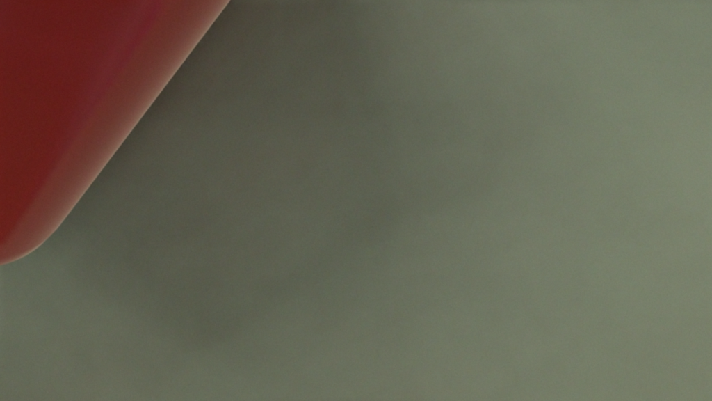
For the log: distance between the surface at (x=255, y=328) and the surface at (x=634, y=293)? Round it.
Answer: 0.12 meters.
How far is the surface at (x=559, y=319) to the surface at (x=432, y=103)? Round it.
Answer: 0.08 meters.
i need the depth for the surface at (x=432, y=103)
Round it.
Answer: 0.23 meters.
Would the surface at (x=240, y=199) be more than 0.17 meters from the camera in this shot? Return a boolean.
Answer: True
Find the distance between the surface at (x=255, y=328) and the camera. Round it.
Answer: 0.28 meters.
